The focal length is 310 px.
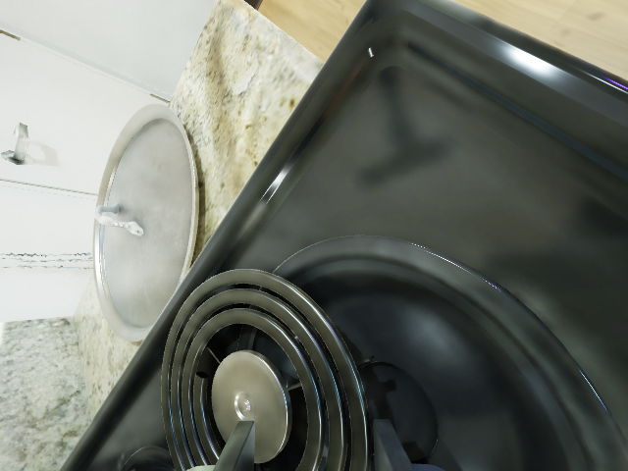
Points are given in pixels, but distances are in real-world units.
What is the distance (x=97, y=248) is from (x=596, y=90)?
0.610 metres

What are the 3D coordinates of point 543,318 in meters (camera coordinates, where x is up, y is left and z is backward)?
(-0.027, -0.076, -0.101)

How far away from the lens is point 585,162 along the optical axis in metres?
0.096

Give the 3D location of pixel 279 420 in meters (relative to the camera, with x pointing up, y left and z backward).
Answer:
(-0.094, 0.018, -0.156)

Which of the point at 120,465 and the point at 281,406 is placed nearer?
the point at 281,406

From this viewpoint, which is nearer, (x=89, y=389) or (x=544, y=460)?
(x=544, y=460)

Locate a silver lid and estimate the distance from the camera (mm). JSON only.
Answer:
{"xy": [143, 177], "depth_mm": 396}

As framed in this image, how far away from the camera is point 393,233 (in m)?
0.136

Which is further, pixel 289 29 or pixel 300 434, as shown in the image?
pixel 289 29

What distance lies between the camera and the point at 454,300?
12.1 cm

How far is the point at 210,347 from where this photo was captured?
195mm

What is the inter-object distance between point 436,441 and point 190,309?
15.7cm

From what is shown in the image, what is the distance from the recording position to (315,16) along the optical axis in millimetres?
1459

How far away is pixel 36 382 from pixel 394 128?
648mm

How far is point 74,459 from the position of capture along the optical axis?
32.8 centimetres

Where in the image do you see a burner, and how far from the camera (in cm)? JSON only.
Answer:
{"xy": [251, 389], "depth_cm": 16.7}

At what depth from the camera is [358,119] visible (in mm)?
152

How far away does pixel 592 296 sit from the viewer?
0.310ft

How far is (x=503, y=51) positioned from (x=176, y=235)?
0.335 meters
